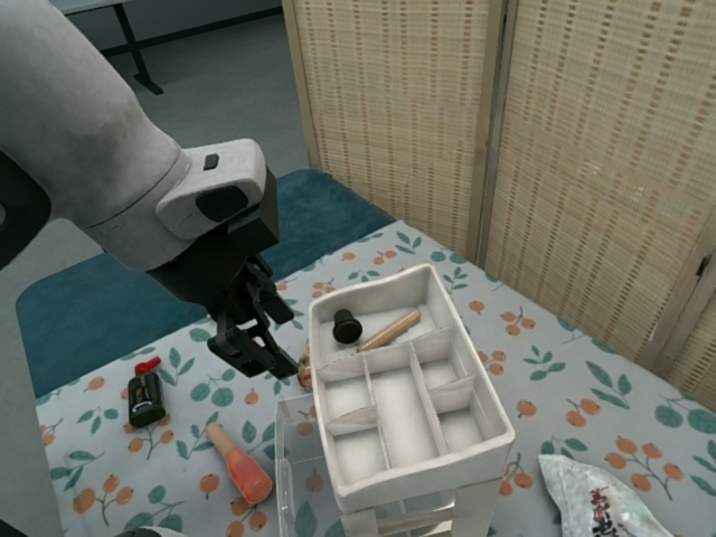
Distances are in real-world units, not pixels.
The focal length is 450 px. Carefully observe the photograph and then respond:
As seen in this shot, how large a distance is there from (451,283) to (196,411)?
0.462m

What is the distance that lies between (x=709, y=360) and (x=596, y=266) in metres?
0.212

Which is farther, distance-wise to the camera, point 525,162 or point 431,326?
point 525,162

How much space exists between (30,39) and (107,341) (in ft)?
2.104

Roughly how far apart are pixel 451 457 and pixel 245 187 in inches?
9.54

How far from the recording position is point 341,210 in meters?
1.002

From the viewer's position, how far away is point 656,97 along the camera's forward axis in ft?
1.933

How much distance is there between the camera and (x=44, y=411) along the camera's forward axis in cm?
67.0

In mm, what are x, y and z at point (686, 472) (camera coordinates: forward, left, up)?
(528, -386, -240)

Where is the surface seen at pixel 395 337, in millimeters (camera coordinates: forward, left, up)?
(471, -39, -72)

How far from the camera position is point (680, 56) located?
1.789 ft

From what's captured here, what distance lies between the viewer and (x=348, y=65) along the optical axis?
0.962 m

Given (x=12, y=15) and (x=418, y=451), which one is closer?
(x=12, y=15)

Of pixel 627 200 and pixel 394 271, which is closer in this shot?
pixel 627 200

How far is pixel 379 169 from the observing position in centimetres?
109.1

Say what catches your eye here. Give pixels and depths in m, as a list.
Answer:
- black tapered cylinder (347, 322): 0.453 m
- dark green bottle (144, 414): 0.618 m
- wooden stick (412, 316): 0.476 m

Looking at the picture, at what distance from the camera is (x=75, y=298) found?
0.858 metres

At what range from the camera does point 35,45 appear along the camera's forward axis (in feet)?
0.761
